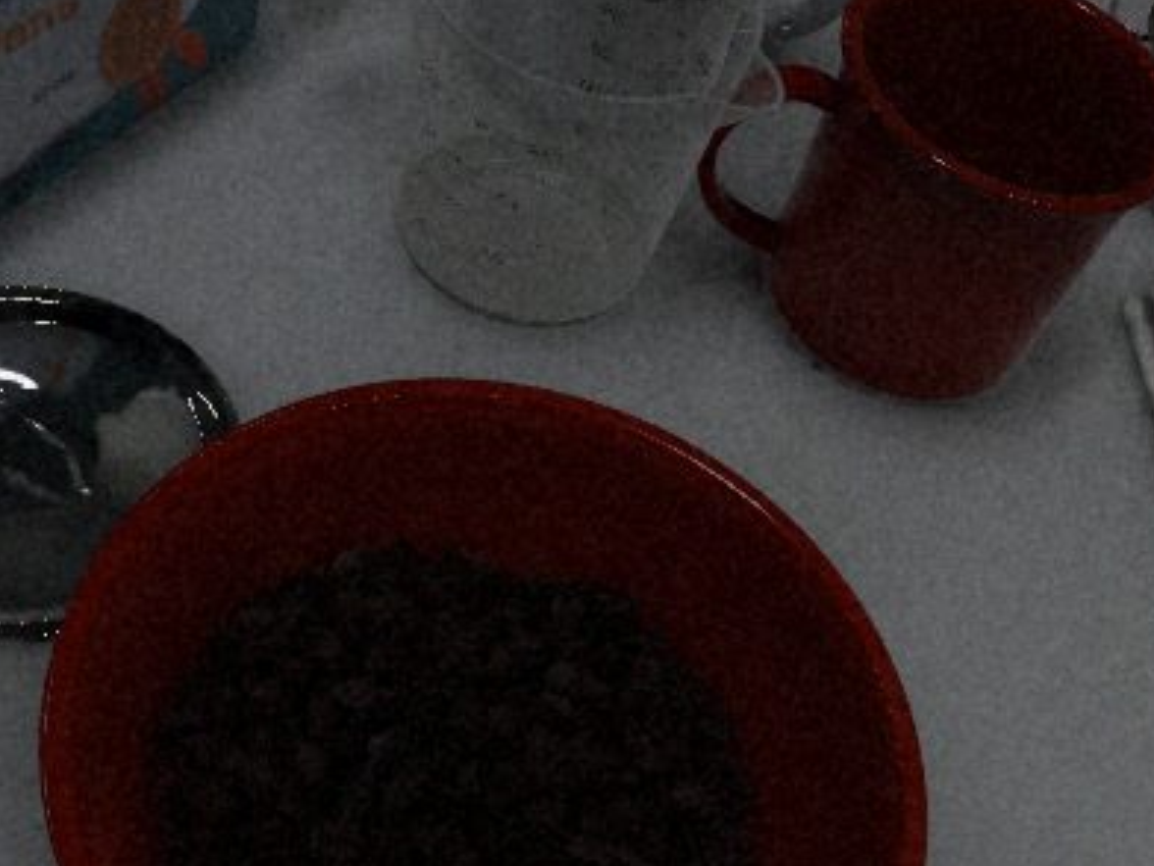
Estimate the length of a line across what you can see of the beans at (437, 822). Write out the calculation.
Real size ≈ 12.0 cm
Endpoints: (159, 837), (744, 807)
Size in the image = sqrt((744 - 159)^2 + (837 - 807)^2) = 586 px
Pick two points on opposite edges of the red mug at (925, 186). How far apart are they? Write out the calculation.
Real size ≈ 11.4 cm
Endpoints: (789, 329), (1097, 7)
Size in the image = sqrt((1097 - 789)^2 + (329 - 7)^2) = 446 px
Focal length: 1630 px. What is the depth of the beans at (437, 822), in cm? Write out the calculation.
Depth = focal length * real size / size in the image = 1630 * 12.0 / 586 = 33.4 cm
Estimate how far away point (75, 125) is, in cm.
41.3
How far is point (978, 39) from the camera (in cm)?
43.8
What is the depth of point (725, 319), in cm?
44.8
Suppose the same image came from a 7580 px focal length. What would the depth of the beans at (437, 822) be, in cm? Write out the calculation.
Depth = focal length * real size / size in the image = 7580 * 12.0 / 586 = 155.2 cm
